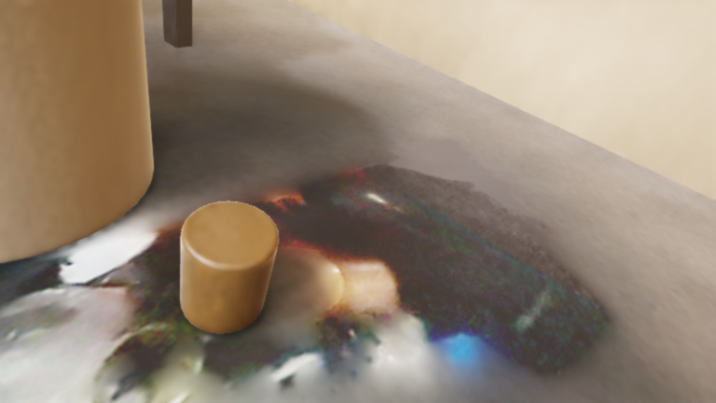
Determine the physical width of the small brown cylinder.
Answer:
80 mm
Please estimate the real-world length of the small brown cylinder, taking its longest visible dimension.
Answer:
129 mm
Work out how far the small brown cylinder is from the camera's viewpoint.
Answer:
319 mm
